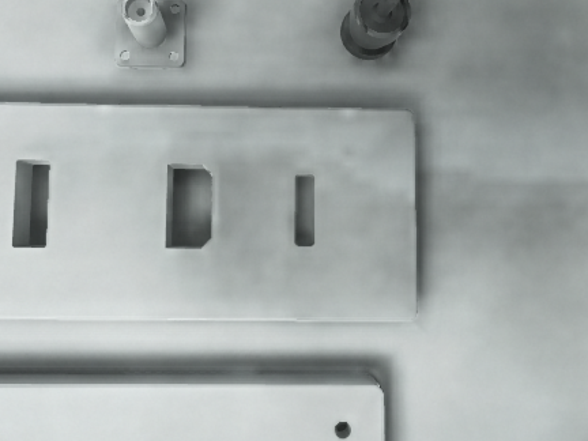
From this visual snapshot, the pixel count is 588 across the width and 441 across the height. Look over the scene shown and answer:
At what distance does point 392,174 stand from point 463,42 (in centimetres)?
4.2

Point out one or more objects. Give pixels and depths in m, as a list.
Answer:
- stepped grey cylinder [384, 25]: 0.121 m

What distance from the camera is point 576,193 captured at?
0.139 m

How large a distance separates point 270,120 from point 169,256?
4.0cm

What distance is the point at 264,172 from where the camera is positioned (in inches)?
4.86

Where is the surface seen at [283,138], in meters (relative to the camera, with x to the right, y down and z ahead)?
(-0.003, -0.020, 0.124)

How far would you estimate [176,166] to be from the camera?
0.416 feet

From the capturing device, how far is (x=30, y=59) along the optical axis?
0.125 metres

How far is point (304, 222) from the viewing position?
0.128 m

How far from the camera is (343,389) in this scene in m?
0.125

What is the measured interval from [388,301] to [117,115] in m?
0.078

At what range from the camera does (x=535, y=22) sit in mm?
139

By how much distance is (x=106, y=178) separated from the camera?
0.392 feet

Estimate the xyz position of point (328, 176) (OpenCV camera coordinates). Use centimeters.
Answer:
(0.8, -1.1, 12.5)

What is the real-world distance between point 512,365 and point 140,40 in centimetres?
12.3
